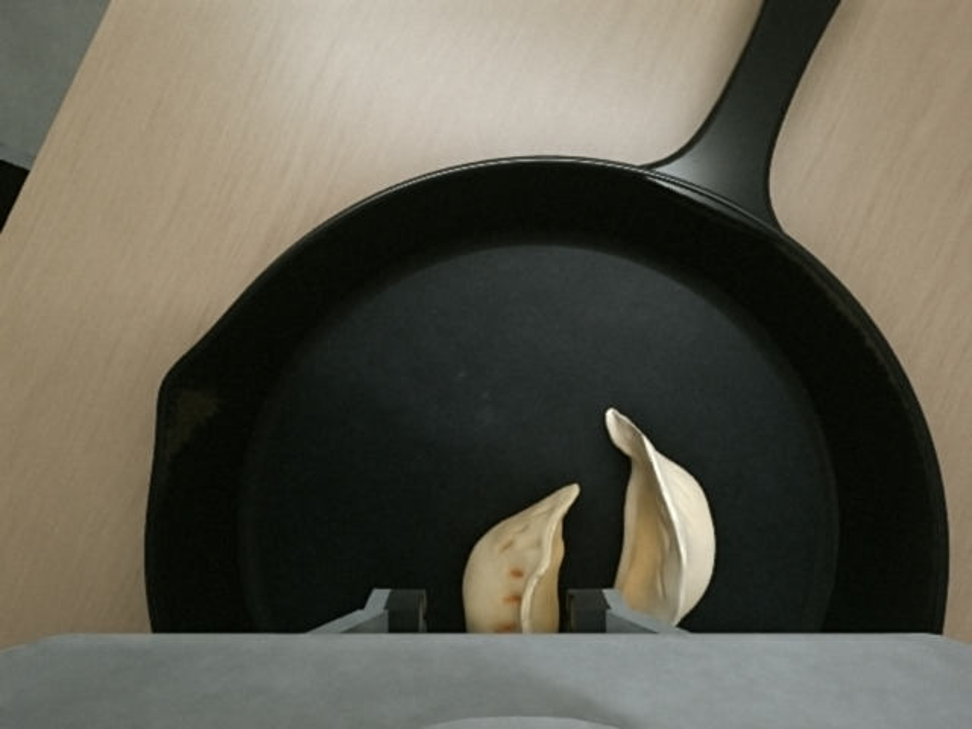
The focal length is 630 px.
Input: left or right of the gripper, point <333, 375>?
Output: Point <333, 375>? left.
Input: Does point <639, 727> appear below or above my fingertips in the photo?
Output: In the photo, point <639, 727> is below the fingertips.
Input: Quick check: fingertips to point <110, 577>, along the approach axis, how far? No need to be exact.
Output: 2 cm forward.
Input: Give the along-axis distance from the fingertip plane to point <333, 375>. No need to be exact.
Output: Looks like 2 cm.
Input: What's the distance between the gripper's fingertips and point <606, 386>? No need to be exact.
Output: About 8 cm straight-line.
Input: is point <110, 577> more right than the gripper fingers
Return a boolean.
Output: false
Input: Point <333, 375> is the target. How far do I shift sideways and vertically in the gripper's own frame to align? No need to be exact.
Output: Move the gripper 5 cm left and 7 cm up.
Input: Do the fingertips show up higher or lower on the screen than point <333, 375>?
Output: The fingertips are lower in the photo.
